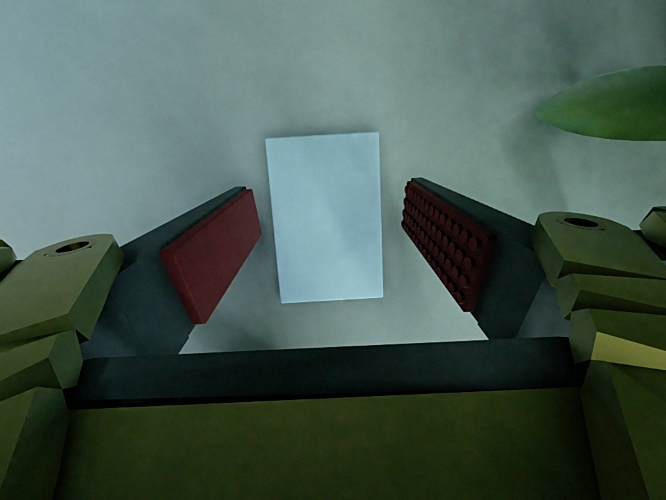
Guess how far the point at 430,379 is from the lens. Answer in mm. Format: JSON
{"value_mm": 21}

Guess how far the light blue flat rectangle at pixel 322,220 is from the lens. Answer in mm. Format: JSON
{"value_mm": 117}

Guess how far the point at 83,107 is from the lens. Answer in mm. Format: JSON
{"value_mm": 113}

Guess how far the point at 367,174 is from the lens. Answer in mm. Format: JSON
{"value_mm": 113}

Guess how far the point at 118,63 is from the lens. Answer in mm. Format: JSON
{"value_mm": 110}

Guess how far the point at 489,103 is from the lens. Answer in mm. Format: JSON
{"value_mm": 112}

I want to know how far the point at 544,154 is from the camera. Answer in mm. Format: JSON
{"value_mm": 115}

